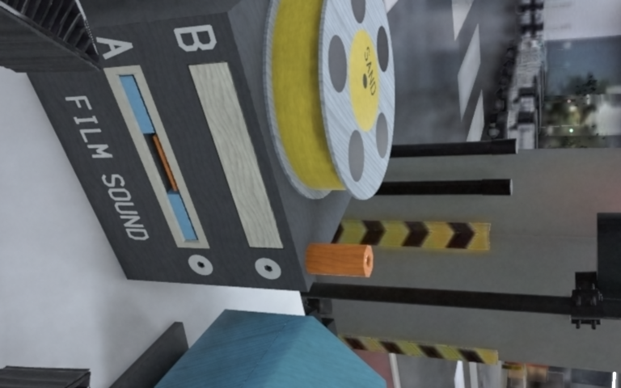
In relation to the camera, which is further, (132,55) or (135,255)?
(135,255)

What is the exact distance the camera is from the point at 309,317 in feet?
1.72

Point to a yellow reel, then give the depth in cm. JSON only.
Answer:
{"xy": [314, 138], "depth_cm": 39.7}

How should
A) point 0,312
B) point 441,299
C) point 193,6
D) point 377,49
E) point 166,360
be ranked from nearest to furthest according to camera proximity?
point 193,6 < point 0,312 < point 377,49 < point 166,360 < point 441,299

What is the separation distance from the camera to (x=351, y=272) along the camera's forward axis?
443 millimetres

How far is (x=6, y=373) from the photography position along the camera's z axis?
17.2 cm

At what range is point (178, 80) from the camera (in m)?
0.38

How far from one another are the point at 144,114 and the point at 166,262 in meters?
0.13

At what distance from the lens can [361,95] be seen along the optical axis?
443 millimetres

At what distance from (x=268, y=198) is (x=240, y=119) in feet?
0.20

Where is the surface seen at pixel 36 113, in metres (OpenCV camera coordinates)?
(-0.188, -0.055, 0.430)

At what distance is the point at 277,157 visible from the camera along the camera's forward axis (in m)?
0.41

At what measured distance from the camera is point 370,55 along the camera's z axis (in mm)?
463

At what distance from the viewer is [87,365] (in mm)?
477

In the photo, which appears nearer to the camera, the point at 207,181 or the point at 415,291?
the point at 207,181

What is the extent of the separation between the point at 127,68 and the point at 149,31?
33 millimetres

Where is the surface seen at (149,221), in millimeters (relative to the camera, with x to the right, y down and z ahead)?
(-120, 21, 468)

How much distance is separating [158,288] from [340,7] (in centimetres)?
30.1
